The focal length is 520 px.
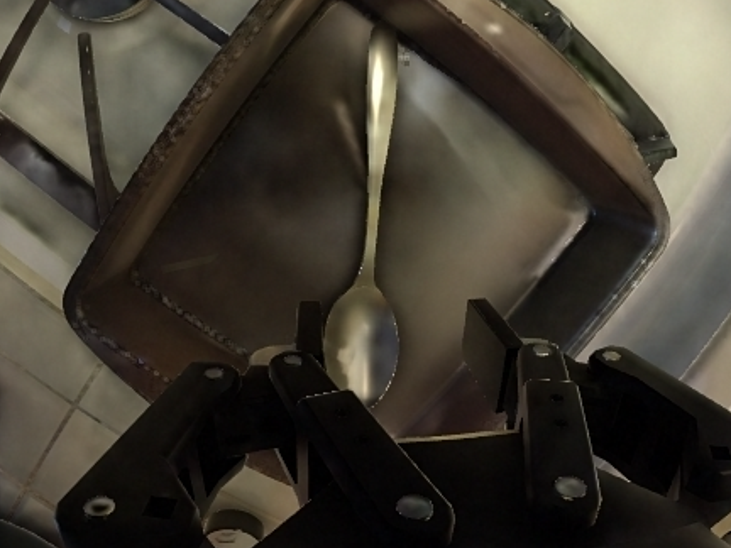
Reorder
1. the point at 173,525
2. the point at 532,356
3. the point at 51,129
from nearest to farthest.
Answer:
1. the point at 173,525
2. the point at 532,356
3. the point at 51,129

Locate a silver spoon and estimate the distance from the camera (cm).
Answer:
[368, 369], 27.2 cm

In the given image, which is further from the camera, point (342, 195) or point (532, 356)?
point (342, 195)

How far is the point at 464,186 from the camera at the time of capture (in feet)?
0.845

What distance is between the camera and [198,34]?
265mm

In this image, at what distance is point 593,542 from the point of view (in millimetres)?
69

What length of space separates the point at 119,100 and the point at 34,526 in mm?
351

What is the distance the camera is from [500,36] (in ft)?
0.614

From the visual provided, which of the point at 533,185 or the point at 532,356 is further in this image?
the point at 533,185

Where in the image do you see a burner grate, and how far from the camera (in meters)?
(92, 208), 0.259 meters

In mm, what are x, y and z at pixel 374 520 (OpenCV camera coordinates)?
(2, 36, 70)

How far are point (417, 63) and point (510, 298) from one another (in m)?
0.137

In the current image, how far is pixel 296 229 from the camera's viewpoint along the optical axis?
256mm

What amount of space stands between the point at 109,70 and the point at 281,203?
14.1 cm

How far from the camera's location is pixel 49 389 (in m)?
0.294

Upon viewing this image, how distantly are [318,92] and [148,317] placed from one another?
14.0 centimetres

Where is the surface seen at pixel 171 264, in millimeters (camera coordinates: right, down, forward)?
(-100, -4, 255)

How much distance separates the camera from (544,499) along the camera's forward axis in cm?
7.2

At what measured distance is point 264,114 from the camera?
23.4 cm
